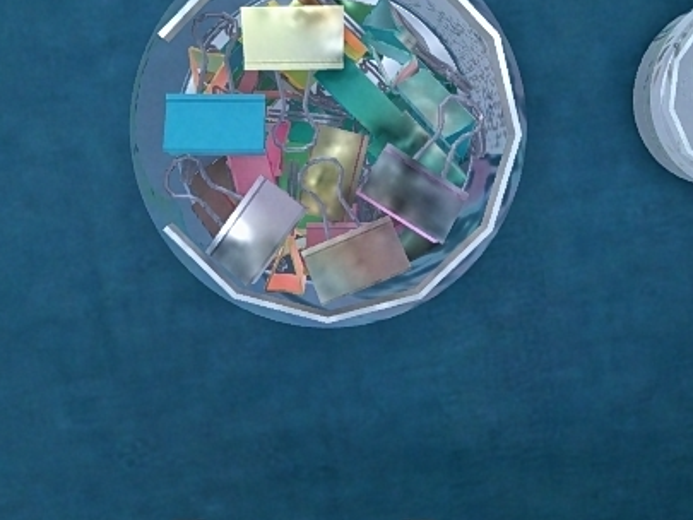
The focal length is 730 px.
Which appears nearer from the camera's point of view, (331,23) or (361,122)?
(331,23)

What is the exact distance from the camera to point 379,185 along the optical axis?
0.608 ft

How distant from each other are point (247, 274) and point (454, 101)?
0.073 metres

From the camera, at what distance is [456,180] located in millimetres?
204

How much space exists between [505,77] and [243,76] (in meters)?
0.078

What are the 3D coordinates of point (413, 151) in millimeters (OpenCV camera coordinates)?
(19, -31, 204)

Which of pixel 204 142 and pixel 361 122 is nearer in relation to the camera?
pixel 204 142

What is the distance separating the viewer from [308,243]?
0.693 feet

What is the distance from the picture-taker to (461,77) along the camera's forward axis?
0.200 metres

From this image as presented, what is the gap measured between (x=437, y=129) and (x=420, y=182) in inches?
0.59

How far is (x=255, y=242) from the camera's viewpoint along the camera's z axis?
7.37 inches

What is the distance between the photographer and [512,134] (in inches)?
7.22

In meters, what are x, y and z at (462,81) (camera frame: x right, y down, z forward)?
(0.032, -0.049, 0.201)

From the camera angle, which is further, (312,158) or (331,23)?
(312,158)

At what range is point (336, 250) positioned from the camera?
0.628 feet

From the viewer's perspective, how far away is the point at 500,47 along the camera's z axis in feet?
0.581

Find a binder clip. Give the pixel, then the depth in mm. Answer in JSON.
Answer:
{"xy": [209, 120], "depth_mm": 183}
